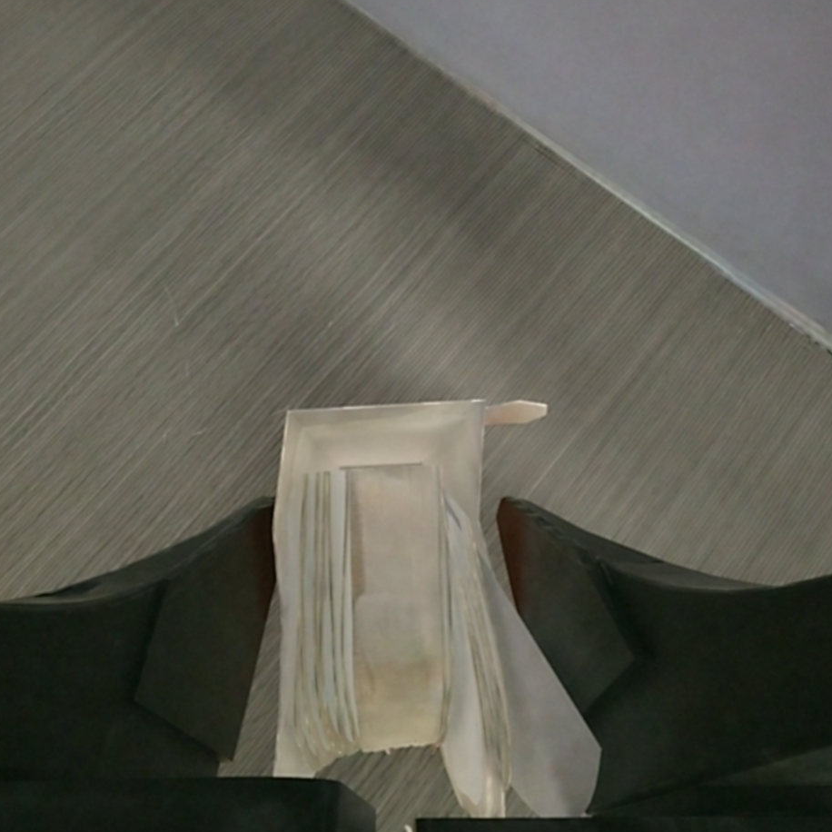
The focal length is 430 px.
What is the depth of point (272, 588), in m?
0.132
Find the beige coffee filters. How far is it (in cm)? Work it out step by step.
Pixel: (392, 647)
Edge pixels: (297, 641), (497, 641)
Size in pixels = 497 - 297 = 200 px
Real size ~ 5.9 cm
Depth = focal length * real size / size in pixels = 430 * 5.9 / 200 = 12.7 cm
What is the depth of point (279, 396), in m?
0.251
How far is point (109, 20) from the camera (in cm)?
30.0
